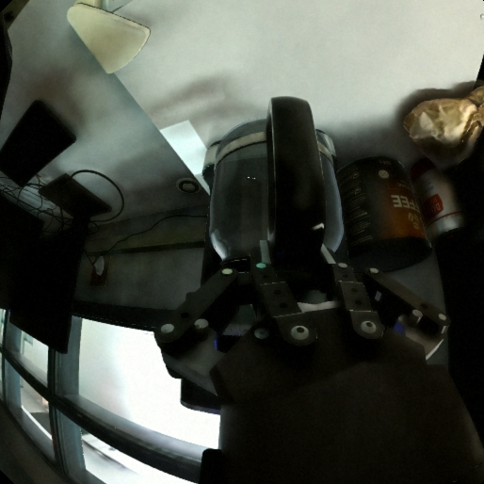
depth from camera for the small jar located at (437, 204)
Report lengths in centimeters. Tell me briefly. The depth is 28.4 centimetres.
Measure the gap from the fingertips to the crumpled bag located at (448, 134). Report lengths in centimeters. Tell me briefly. 27.6 centimetres.
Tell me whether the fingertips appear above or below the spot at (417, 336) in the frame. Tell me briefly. The fingertips appear above the spot at (417, 336) in the frame.
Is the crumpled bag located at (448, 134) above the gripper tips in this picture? Yes.
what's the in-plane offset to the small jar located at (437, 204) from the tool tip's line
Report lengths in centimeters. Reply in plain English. 27.2 centimetres right and 1.7 centimetres up to line up with the small jar located at (437, 204).
